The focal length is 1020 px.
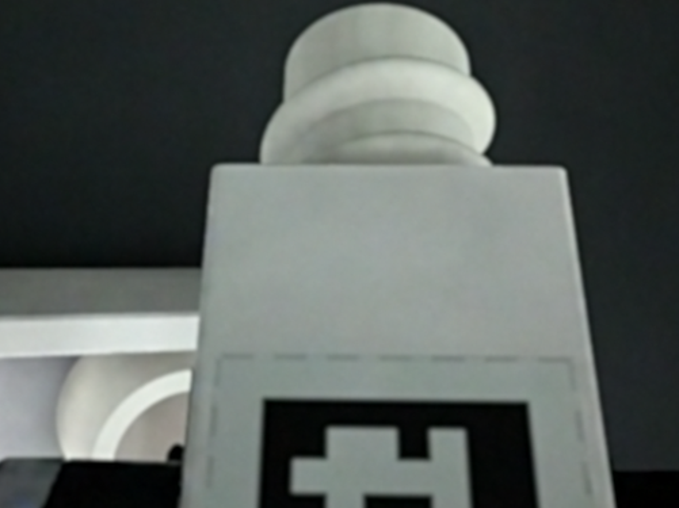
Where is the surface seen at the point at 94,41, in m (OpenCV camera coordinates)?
(-0.041, -0.036, 0.172)

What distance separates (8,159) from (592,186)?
0.396 ft

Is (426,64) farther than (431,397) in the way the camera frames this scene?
Yes

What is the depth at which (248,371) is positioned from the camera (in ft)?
0.247

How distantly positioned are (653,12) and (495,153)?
1.83 inches

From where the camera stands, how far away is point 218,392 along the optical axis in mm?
74

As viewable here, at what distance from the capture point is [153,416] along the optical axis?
183 mm

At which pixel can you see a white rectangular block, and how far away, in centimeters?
[434,300], 7.9 centimeters

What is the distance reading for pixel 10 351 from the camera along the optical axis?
145 mm

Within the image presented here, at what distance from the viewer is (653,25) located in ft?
0.717

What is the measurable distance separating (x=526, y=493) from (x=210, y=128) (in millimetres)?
125

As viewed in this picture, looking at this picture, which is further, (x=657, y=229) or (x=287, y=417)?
(x=657, y=229)

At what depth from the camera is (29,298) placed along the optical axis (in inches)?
6.11

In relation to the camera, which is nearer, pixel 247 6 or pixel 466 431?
pixel 466 431

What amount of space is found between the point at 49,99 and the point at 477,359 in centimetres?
11.7

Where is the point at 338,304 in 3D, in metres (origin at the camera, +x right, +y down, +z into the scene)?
(0.000, 0.004, 0.079)

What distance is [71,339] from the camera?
14.8 cm

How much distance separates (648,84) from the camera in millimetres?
221
